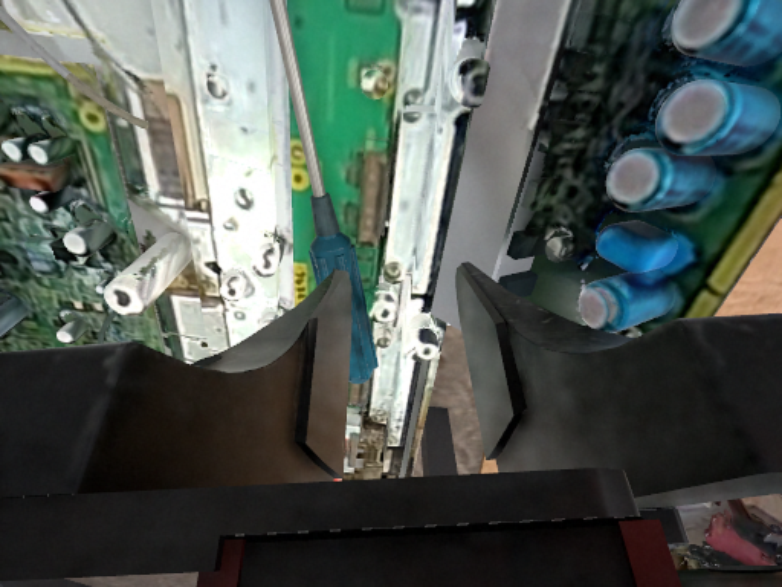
[INFO] tool tip to the blue handled screwdriver: 5 cm
[INFO] L/R of the surface at 95,152 w.r.t. gripper: Left
[INFO] the surface at 512,153 side relative to gripper (left/right): Right
